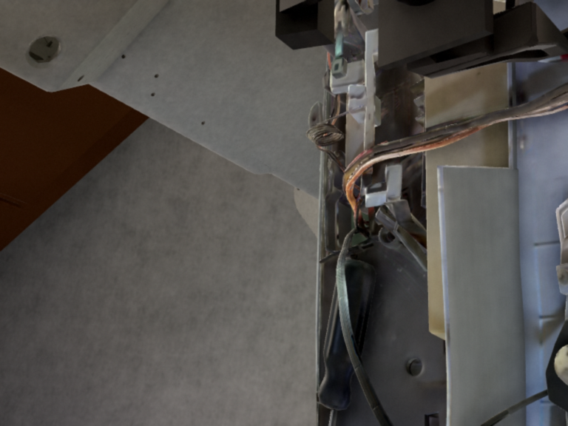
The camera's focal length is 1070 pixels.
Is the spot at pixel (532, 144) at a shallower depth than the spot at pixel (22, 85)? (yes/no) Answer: Yes.
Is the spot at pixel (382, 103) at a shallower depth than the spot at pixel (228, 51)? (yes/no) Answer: Yes.
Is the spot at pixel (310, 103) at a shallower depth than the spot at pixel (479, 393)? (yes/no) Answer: No.
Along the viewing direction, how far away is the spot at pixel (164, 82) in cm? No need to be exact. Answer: 99
